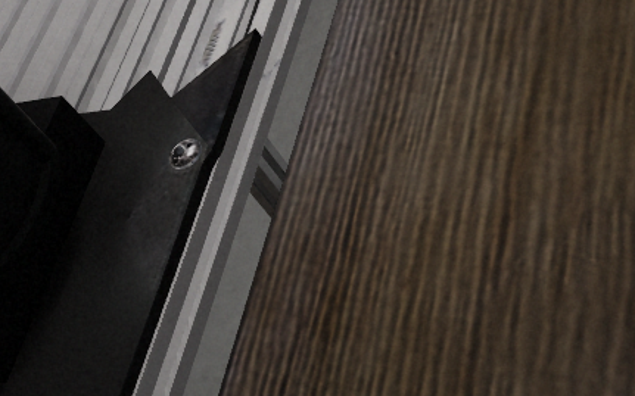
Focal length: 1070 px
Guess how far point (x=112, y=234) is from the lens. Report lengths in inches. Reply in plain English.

The camera sees point (x=112, y=234) at a depth of 12.9in.

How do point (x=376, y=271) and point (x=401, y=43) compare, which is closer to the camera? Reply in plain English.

Of point (x=376, y=271) and point (x=401, y=43), the shallower in depth is point (x=376, y=271).

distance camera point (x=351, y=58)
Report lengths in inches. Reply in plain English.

The estimated depth of point (x=351, y=58) from the camera is 12.8in.

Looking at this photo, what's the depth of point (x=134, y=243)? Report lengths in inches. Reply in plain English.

The camera is separated from point (x=134, y=243) by 12.6in.

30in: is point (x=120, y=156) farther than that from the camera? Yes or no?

No

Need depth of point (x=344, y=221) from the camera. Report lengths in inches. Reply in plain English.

Looking through the camera, point (x=344, y=221) is about 11.3in away.

